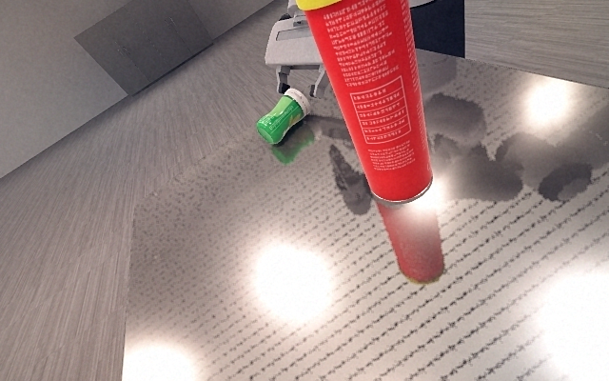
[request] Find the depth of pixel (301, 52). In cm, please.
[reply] 43.8 cm
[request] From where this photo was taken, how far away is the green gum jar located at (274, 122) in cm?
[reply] 43.7 cm
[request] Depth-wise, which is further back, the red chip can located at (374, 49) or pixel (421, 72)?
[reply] pixel (421, 72)
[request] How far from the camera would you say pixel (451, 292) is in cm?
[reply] 22.0 cm
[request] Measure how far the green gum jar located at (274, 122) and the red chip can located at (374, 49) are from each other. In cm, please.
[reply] 27.6 cm
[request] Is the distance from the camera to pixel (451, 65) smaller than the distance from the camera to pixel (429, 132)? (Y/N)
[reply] N
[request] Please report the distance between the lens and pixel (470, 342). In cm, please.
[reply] 19.6 cm
